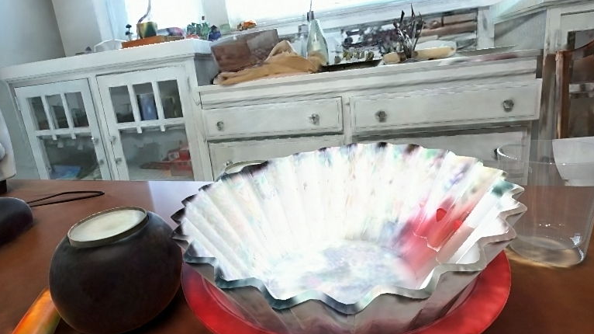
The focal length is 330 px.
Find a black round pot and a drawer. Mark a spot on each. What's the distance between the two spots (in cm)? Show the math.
Black round pot: at (140, 272), depth ~ 16.4 cm
Drawer: at (253, 124), depth ~ 148.2 cm
Gap in the image plane ~ 19.5 cm
Depth gap = 148.2 - 16.4 = 131.8 cm
Total distance = sqrt(gap in the image plane**2 + depth gap**2) = sqrt(19.5**2 + 131.8**2) = 133.2 cm
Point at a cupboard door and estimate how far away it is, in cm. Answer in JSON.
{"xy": [181, 140], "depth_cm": 163.9}
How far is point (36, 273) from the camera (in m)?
0.249
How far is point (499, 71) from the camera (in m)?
1.256
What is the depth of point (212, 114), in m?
1.512
